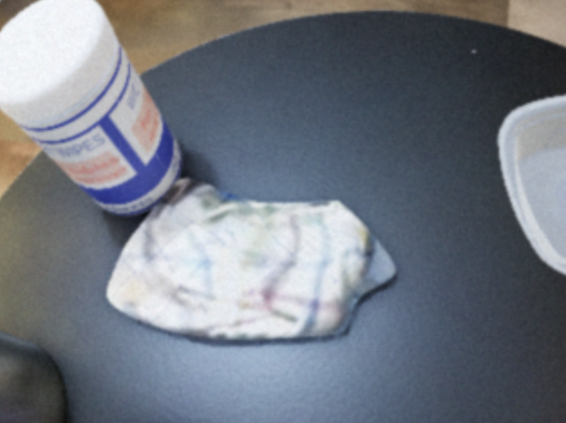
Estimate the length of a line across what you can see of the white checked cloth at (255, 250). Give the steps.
Actual size ~ 12.5 cm
Edges: (242, 339), (263, 202)
Apparent size = sqrt((263 - 242)**2 + (339 - 202)**2) = 139 px
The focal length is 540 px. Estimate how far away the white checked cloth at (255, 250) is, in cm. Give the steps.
Depth = focal length * actual size / apparent size = 540 * 12.5 / 139 = 48.6 cm
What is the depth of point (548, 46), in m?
0.559
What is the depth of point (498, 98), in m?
0.535
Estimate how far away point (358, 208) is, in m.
0.498
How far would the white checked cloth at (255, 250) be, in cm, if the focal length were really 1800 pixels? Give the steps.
Depth = focal length * actual size / apparent size = 1800 * 12.5 / 139 = 161.9 cm
